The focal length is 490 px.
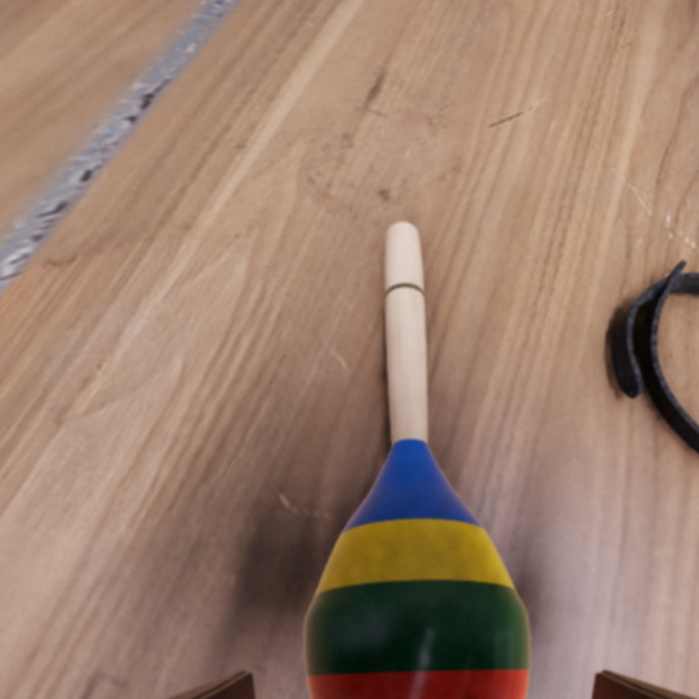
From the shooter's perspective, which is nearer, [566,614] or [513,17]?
[566,614]

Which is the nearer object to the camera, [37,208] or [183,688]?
[183,688]

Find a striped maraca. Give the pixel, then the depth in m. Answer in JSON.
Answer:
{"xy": [460, 659], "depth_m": 0.101}

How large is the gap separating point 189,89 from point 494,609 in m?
0.293

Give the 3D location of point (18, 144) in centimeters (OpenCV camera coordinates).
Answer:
(-16.8, -10.5, 27.6)

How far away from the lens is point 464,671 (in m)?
0.100

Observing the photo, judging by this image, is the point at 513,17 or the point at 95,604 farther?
the point at 513,17

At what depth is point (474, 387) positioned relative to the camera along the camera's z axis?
0.613 feet

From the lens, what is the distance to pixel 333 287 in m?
0.215

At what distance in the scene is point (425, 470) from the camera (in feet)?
0.466

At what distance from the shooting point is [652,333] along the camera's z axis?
0.564 ft

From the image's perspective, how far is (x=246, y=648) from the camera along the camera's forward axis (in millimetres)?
158

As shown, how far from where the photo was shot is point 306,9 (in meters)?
0.307

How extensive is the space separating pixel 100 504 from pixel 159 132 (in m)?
0.188

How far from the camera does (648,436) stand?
0.559 ft

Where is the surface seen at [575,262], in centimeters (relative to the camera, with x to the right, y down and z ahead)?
(10.0, -3.8, 20.7)

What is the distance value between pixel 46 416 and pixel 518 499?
0.181 metres

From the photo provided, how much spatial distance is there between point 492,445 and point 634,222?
4.99 inches
